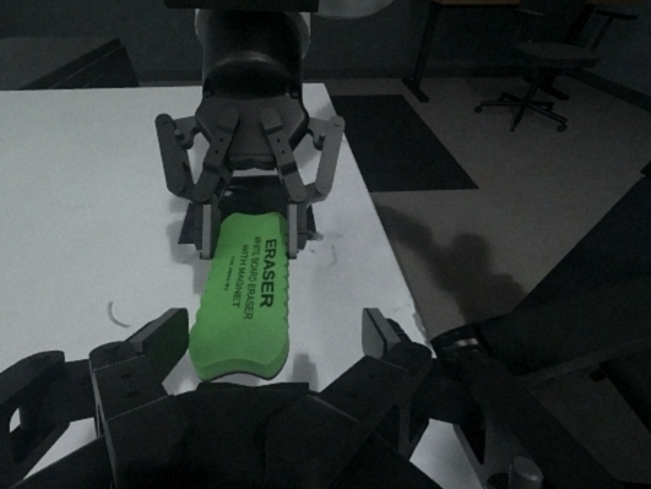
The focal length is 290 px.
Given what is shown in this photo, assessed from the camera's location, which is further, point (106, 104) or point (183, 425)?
point (106, 104)

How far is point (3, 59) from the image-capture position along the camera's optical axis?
936 mm

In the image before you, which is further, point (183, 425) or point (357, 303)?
point (357, 303)

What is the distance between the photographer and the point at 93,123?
0.494 metres

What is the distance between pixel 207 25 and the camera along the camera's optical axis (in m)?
0.191

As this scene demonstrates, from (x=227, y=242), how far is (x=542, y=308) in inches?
20.85

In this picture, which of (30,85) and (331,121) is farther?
(30,85)

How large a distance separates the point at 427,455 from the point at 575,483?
0.562ft

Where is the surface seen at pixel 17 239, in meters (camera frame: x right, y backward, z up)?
(-0.343, -0.295, 0.006)

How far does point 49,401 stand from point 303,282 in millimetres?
209

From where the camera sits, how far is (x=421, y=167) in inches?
72.23

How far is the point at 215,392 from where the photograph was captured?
0.076 meters

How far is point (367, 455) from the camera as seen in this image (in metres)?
0.060

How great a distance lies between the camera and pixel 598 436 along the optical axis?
0.899m

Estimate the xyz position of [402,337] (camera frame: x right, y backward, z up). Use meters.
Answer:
(0.030, -0.120, -0.037)

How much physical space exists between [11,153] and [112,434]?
0.609 meters

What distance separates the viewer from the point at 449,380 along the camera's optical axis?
0.305 feet

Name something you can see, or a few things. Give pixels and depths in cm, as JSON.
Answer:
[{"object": "green eraser", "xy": [258, 318], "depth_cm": 16.3}]
